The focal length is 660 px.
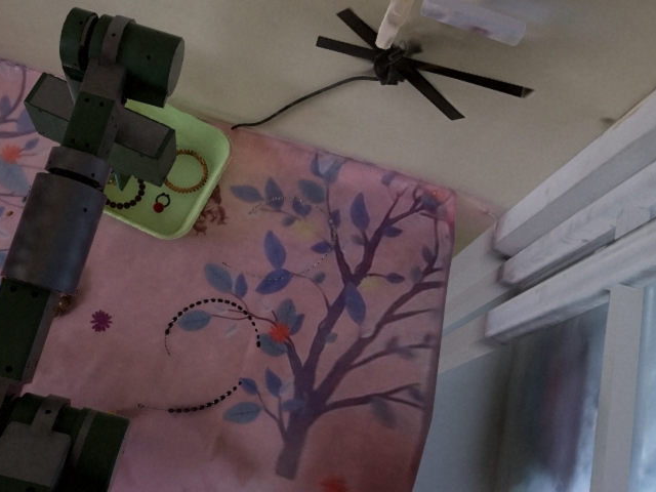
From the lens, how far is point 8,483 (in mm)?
449

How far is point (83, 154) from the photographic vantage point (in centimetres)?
53.1

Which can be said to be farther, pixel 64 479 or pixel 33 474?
pixel 64 479

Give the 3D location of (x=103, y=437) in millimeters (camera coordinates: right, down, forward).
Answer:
(-172, 146, 499)

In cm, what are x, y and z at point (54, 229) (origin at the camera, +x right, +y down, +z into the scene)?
(-21.5, -1.3, 51.3)

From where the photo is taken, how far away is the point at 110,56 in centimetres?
54.8

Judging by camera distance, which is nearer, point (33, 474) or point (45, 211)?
point (33, 474)

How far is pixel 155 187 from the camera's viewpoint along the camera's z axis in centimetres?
88.5

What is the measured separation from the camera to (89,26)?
21.65 inches

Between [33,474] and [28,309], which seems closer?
[33,474]

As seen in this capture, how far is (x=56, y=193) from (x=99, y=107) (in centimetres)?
8.3

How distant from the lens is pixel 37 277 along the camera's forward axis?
1.657 ft

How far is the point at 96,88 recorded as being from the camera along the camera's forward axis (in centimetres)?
54.7

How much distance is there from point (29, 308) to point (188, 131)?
0.439 meters

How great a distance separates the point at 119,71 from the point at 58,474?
12.75 inches

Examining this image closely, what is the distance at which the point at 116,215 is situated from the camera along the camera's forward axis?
804 mm

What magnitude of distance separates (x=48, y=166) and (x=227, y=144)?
365mm
